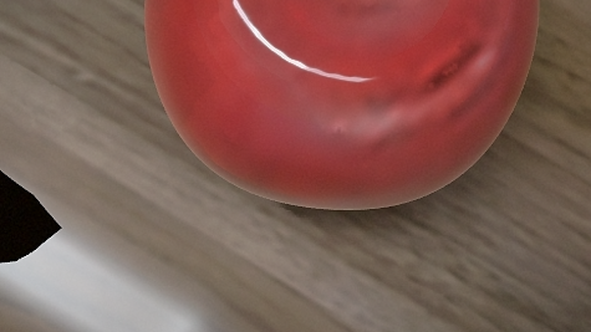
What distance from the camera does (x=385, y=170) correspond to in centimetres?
15.8

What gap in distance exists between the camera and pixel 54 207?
0.214m

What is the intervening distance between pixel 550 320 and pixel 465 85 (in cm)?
8.5

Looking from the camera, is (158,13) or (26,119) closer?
(158,13)

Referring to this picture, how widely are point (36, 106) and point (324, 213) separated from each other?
0.231ft

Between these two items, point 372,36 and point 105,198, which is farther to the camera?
point 105,198

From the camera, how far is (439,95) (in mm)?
150

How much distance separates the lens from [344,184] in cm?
16.1

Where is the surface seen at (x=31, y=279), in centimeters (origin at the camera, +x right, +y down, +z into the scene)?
(-5.9, 2.5, 21.2)

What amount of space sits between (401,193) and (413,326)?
56mm

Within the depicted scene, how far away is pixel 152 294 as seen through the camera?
212mm

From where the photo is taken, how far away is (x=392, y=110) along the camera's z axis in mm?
149

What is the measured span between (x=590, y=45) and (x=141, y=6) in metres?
0.105

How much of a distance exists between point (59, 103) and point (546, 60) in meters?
0.113

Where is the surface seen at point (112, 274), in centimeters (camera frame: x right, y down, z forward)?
(-4.1, 2.4, 21.3)

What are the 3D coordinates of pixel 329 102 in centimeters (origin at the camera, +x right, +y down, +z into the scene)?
(0.5, -1.0, 14.8)

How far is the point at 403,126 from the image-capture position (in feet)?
0.494

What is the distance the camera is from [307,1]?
150mm

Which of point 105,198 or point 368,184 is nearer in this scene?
point 368,184

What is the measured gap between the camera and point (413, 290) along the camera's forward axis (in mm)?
214

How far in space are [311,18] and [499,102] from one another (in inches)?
1.38
